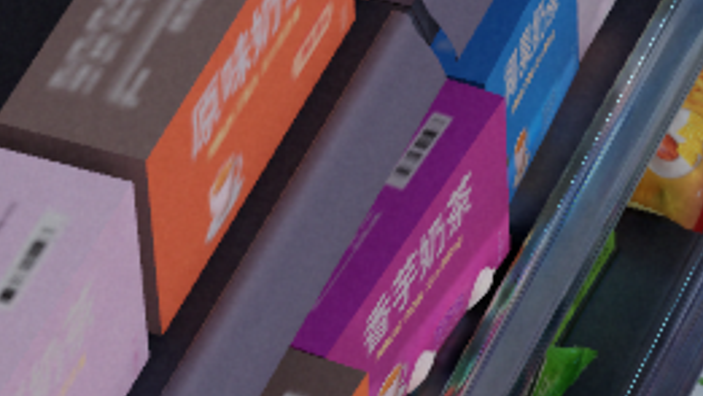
The estimated depth of point (542, 111) from the camera is 423 cm.
Along the camera's viewing axis, point (397, 198) is 401 cm out.
Point (79, 375) lies at a distance from point (305, 222) of about 24 cm.
Between point (394, 206) and point (6, 375), the one that lies farther from the camera is point (394, 206).
The range from the camera to point (79, 375) is 350 cm.
The segment joining point (397, 198) and point (270, 122) has a length of 33 cm.
From the viewpoint of this photo, point (305, 222) is 368 cm away.
